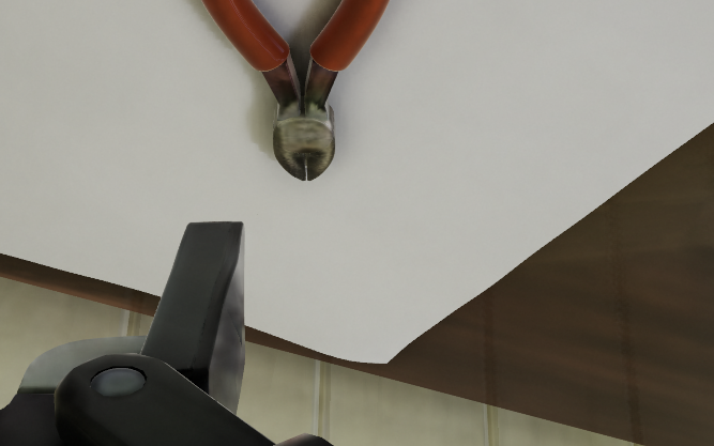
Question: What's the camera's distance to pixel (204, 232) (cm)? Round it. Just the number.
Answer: 15

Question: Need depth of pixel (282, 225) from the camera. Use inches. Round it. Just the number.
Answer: 16

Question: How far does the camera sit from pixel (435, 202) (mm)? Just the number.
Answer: 390

